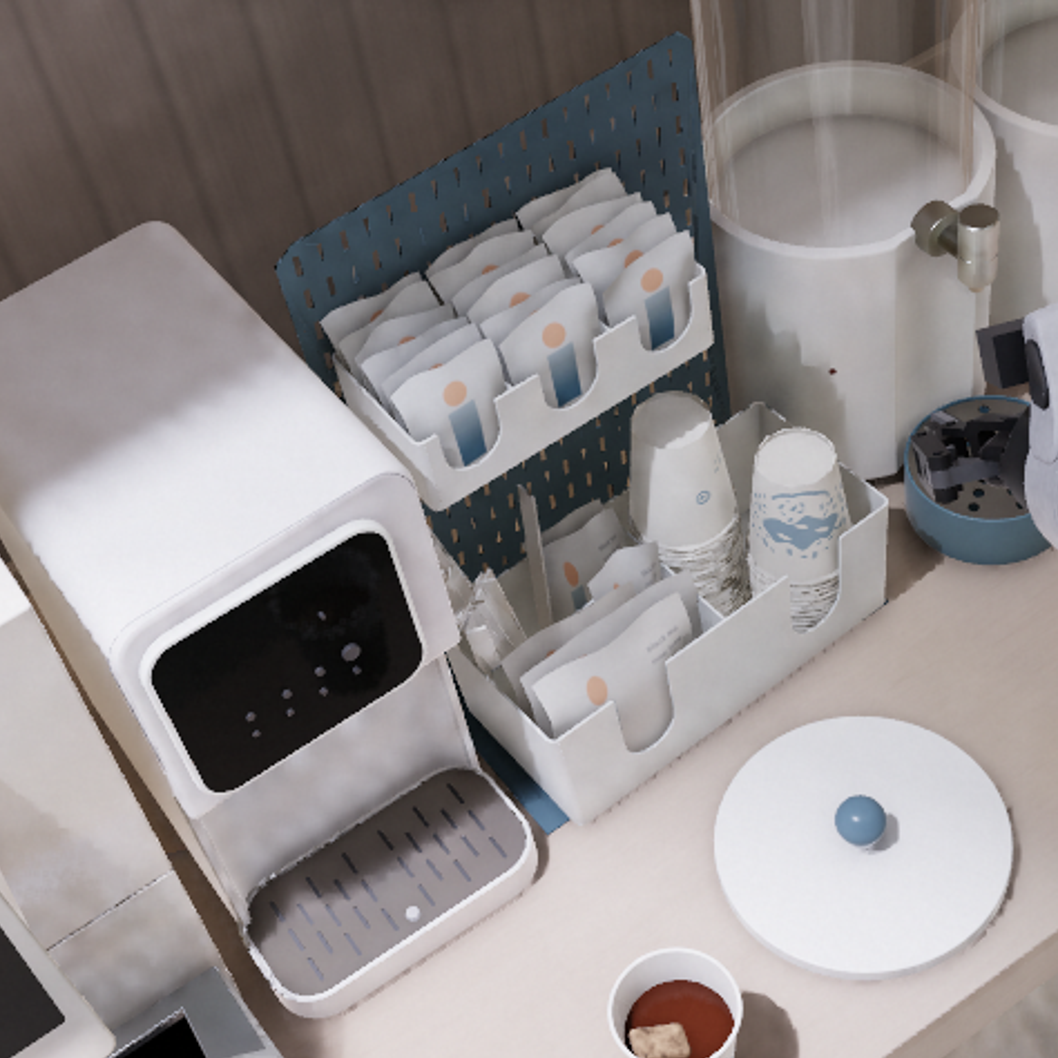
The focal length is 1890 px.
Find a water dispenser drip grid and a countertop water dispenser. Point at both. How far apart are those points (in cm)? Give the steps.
Water dispenser drip grid: pixel (373, 851), depth ≈ 121.7 cm
Countertop water dispenser: pixel (248, 525), depth ≈ 97.2 cm
Offset across the image ≈ 21.3 cm
Depth offset = 121.7 − 97.2 = 24.5 cm
Straight-line distance = √(offset across the image² + depth offset²) = √(21.3² + 24.5²) = 32.5 cm
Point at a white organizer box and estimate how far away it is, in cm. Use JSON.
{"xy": [570, 775], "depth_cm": 118.8}
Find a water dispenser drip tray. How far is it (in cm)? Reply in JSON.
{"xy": [512, 878], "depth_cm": 119.3}
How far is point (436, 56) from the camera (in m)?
1.36
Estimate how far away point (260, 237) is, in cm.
137.5
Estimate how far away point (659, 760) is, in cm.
124.6
